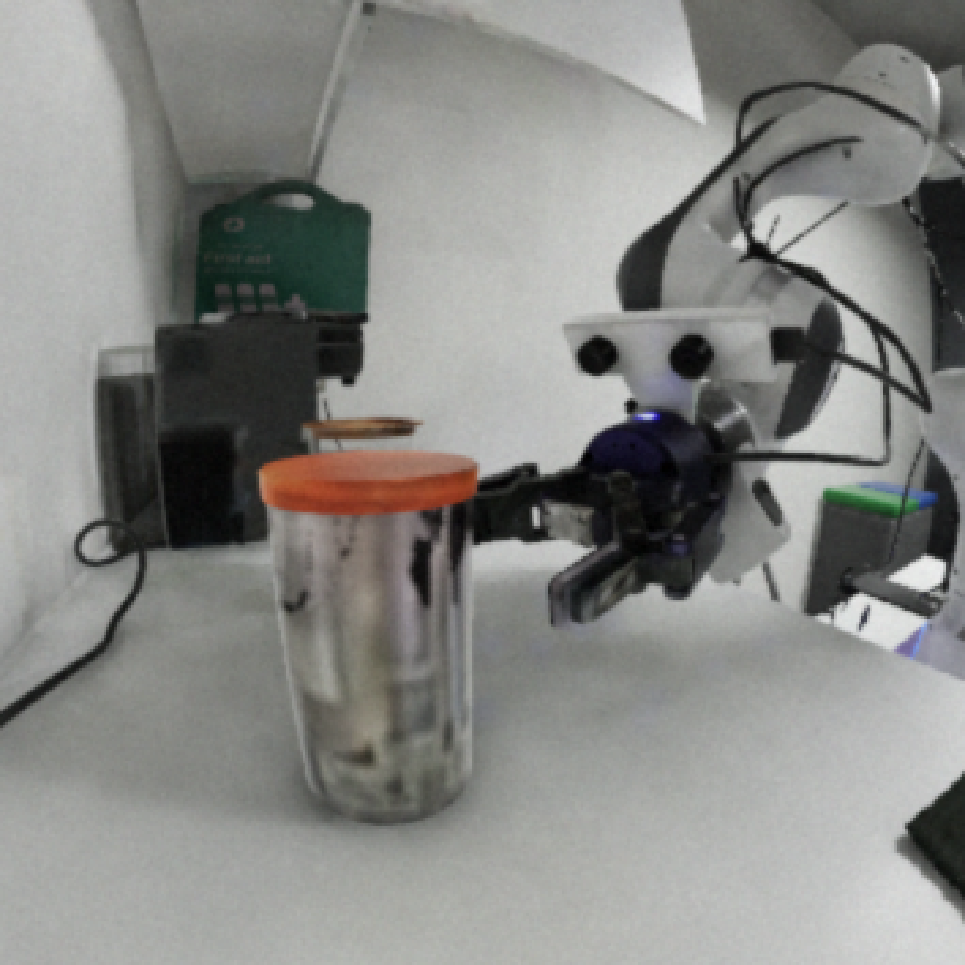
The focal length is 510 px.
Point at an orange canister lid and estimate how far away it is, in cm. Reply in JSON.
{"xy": [434, 483], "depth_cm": 14.5}
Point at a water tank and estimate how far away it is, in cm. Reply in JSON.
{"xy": [140, 511], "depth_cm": 46.4}
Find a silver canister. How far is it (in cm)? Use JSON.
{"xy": [380, 598], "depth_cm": 14.6}
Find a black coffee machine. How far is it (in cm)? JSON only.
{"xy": [219, 412], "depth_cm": 47.6}
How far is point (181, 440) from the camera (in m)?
0.463
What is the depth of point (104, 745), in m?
0.182
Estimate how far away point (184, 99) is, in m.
0.532
